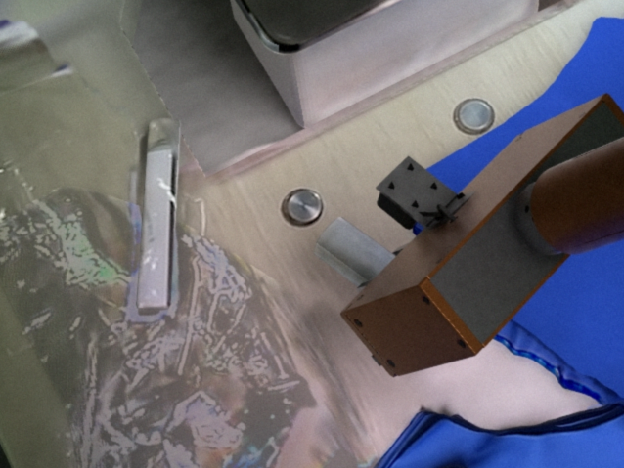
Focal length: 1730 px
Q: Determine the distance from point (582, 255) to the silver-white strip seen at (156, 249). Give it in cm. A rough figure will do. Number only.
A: 25
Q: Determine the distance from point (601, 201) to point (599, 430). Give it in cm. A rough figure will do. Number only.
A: 25
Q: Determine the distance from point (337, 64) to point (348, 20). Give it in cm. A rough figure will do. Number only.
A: 8
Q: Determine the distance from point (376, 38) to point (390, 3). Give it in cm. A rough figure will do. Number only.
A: 7
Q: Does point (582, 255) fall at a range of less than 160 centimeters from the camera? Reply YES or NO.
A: YES
